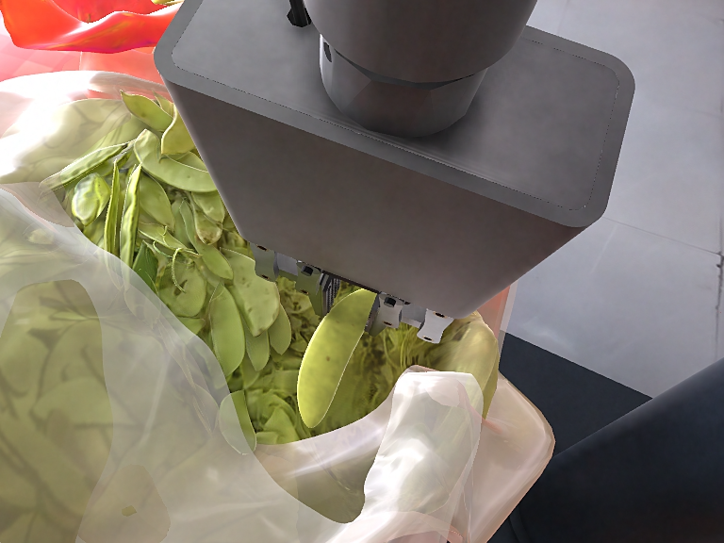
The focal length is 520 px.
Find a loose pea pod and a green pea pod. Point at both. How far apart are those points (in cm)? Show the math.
Loose pea pod: at (144, 147), depth ≈ 40.8 cm
Green pea pod: at (321, 368), depth ≈ 30.0 cm
Difference in the image plane ≈ 21.0 cm
Depth difference = 40.8 - 30.0 = 10.8 cm
Distance = sqrt(difference in the image plane^2 + depth difference^2) = sqrt(21.0^2 + 10.8^2) = 23.6 cm
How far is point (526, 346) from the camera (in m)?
1.001
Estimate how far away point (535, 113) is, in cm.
11.0
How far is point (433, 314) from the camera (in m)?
0.208
